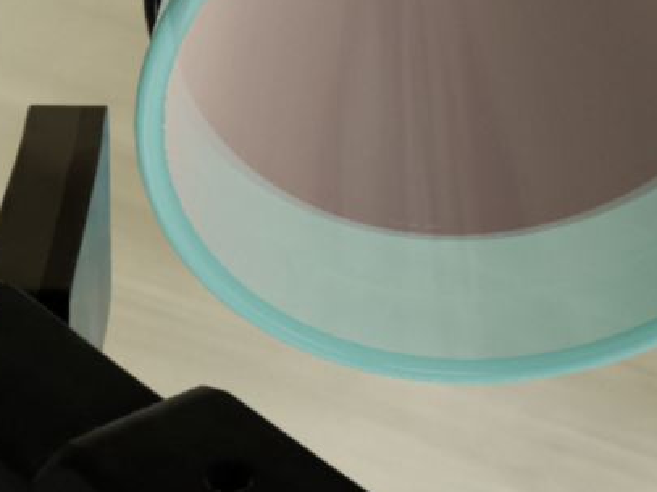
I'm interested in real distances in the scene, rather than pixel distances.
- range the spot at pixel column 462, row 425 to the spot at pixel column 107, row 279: 30.0cm.
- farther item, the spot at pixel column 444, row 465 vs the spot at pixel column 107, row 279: The spot at pixel column 444, row 465.
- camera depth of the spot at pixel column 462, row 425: 44.8cm.
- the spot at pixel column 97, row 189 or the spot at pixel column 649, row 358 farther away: The spot at pixel column 649, row 358.
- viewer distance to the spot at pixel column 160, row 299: 41.1cm.
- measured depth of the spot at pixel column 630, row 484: 46.7cm.
